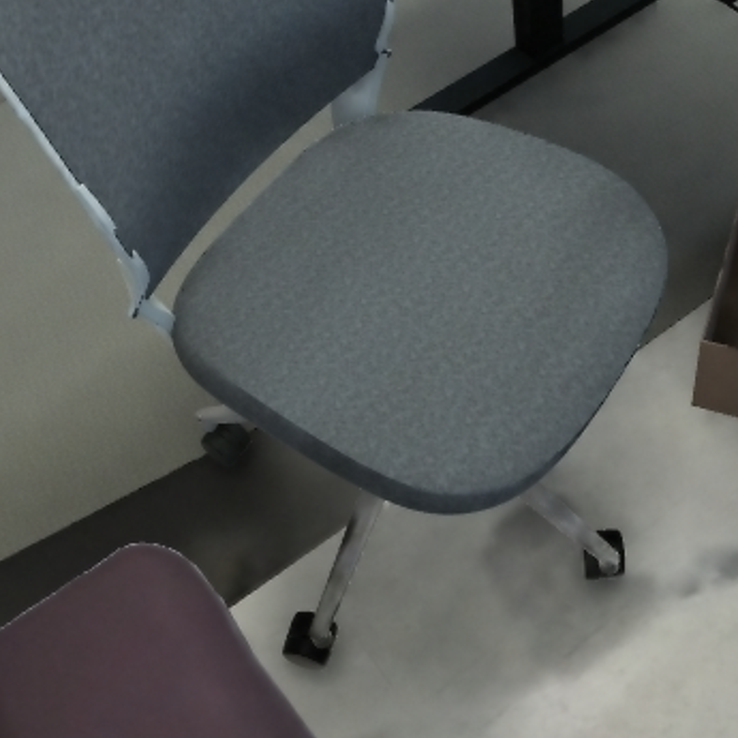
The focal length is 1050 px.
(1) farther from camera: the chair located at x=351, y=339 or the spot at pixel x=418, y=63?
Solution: the spot at pixel x=418, y=63
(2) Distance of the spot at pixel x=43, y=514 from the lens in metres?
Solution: 1.570 metres
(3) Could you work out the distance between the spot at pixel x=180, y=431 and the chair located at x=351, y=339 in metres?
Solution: 0.598 metres
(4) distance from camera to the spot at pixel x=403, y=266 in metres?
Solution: 1.137 metres
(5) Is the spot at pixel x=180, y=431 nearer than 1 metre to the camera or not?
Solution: no
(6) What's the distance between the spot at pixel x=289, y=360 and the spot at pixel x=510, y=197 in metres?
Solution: 0.312 metres
